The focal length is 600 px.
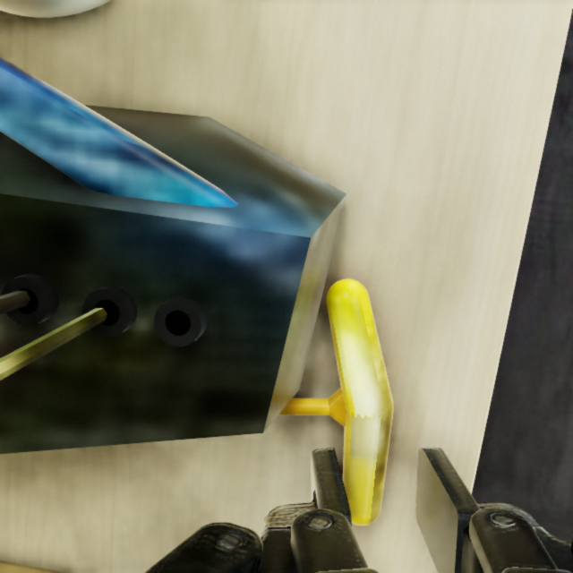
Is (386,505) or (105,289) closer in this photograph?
(105,289)

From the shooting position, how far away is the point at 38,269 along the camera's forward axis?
5.10 inches

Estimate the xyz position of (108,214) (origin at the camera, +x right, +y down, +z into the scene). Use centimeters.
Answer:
(-3.8, -1.5, 12.8)

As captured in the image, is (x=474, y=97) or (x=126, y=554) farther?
(x=126, y=554)

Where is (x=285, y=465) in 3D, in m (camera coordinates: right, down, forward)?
(0.000, 0.054, 0.180)

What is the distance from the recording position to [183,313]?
13.3 centimetres

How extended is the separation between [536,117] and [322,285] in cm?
6.9

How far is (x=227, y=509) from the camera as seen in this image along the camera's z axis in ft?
0.610

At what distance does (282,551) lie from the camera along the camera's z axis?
0.392 ft

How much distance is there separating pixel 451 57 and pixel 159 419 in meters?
0.114

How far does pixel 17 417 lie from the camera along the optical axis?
0.456ft

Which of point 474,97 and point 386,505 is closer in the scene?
point 474,97

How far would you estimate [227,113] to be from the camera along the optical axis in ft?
0.521

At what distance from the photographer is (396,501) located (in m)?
0.177

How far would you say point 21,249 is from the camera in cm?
12.8

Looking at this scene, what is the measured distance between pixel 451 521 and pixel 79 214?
106 mm

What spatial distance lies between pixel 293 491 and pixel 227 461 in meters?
0.022
